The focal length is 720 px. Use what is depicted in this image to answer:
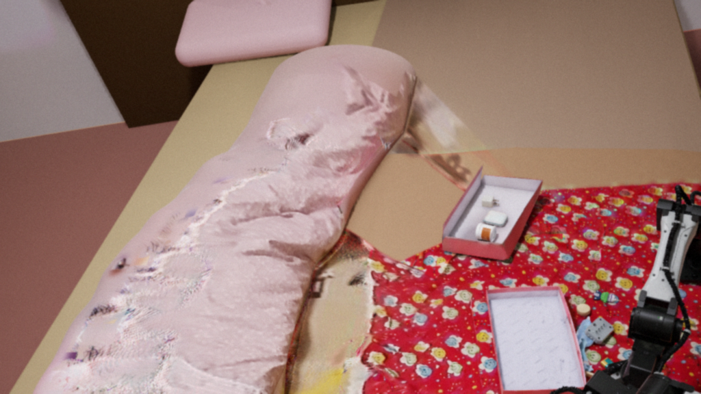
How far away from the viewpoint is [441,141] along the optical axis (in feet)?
7.617

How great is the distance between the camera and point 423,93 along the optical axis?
2573mm

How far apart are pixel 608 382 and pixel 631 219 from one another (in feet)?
2.916

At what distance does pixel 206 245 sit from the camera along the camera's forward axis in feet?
6.056

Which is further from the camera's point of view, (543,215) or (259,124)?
(259,124)

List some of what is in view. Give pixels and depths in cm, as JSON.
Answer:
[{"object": "grey plastic block", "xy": [593, 330], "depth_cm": 161.3}, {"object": "pink box", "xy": [454, 234], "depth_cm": 192.3}, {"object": "pale pink bedding", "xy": [217, 297], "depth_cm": 173.1}]

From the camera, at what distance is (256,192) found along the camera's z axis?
199.4cm

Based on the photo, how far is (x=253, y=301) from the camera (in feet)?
5.768

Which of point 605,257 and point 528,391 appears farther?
point 605,257

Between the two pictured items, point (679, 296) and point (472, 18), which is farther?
point (472, 18)

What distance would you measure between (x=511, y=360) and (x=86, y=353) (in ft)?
3.149

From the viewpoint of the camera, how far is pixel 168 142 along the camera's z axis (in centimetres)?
265.2

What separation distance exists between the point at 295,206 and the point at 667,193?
3.333 feet

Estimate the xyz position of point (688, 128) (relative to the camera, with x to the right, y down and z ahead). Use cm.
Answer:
(101.1, -20.6, 216.4)

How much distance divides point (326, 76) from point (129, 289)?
997mm

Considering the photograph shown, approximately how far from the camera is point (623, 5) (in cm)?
277.8

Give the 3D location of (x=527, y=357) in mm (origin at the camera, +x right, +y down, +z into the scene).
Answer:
(392, 356, 1602)

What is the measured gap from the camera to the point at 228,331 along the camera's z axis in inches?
66.40
